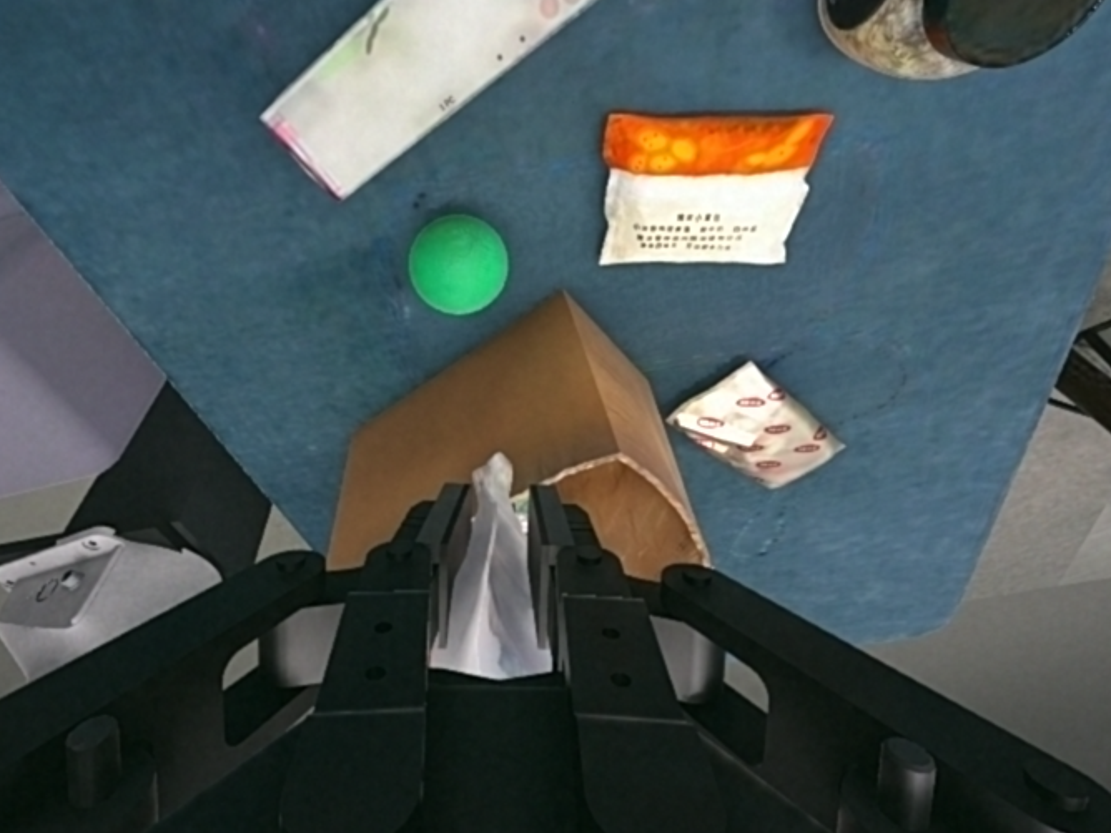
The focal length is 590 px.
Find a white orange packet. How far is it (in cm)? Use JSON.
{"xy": [714, 177], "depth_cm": 35.3}
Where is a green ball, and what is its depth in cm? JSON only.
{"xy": [469, 271], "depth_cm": 34.9}
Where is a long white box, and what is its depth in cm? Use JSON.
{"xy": [408, 49], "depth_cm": 28.5}
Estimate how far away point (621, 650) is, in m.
0.075
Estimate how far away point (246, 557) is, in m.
0.692
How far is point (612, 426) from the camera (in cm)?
32.4
